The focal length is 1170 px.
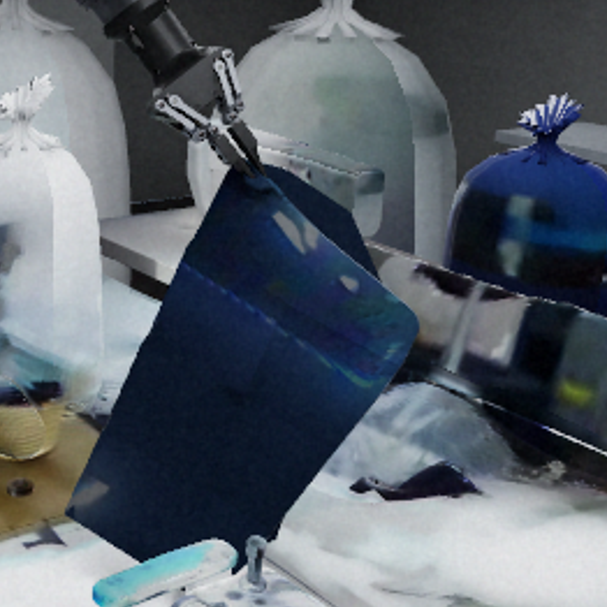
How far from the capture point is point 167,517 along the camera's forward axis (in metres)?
1.124

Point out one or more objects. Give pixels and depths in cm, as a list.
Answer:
- white bag (8, 216): 153.3 cm

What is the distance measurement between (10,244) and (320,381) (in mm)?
638

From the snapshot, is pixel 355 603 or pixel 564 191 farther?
pixel 564 191

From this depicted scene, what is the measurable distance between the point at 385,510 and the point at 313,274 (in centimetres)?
41.5

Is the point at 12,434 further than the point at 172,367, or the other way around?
the point at 12,434

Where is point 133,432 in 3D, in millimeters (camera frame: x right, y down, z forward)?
(-165, 125, 1126)

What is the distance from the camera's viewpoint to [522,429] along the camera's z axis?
1.661m

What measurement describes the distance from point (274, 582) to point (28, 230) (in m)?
0.863

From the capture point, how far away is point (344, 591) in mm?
1196

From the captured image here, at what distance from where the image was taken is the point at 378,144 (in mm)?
2980

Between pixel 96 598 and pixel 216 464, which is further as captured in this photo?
pixel 216 464

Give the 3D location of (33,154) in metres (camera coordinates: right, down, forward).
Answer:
(-0.373, -0.207, 1.586)

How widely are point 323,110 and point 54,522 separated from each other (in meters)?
1.850

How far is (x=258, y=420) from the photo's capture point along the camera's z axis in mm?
1087

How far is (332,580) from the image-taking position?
47.81 inches

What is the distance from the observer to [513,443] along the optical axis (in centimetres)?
161.2

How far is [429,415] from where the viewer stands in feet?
5.291
